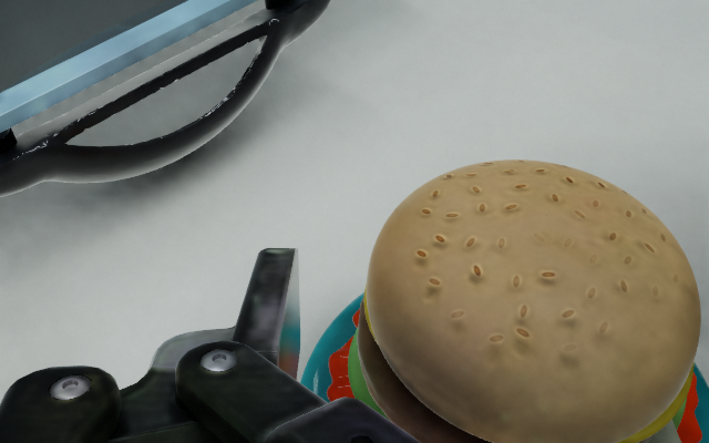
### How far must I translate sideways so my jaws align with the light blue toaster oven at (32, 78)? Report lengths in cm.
left by 12.2 centimetres

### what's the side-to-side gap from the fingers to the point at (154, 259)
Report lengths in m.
left by 0.093 metres

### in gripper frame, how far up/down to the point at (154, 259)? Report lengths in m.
down by 0.033 metres

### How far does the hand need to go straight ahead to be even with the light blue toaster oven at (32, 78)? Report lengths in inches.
2.9 inches

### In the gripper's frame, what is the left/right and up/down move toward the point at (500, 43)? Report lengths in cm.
right by 1.9 centimetres; up by 1.3 centimetres

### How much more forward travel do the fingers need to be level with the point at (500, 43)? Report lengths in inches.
6.5 inches

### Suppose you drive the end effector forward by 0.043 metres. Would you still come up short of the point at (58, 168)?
yes

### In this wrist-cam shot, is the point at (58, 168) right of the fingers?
no

